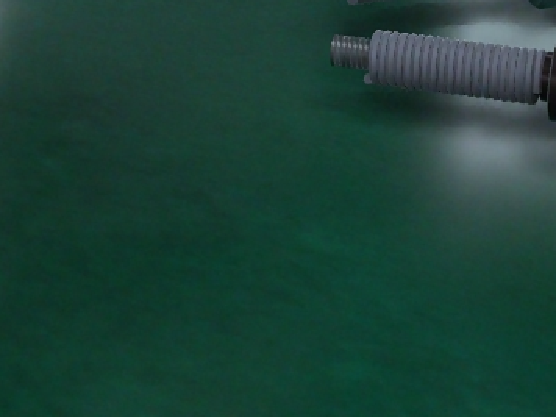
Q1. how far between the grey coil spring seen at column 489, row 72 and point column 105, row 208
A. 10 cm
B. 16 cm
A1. A. 10 cm

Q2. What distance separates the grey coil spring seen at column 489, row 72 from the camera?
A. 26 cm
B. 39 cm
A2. B. 39 cm

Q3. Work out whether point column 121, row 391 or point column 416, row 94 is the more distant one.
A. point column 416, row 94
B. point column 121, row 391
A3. A. point column 416, row 94

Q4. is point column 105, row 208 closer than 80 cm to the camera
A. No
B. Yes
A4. B. Yes

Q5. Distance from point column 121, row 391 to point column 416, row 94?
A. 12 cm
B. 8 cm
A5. A. 12 cm

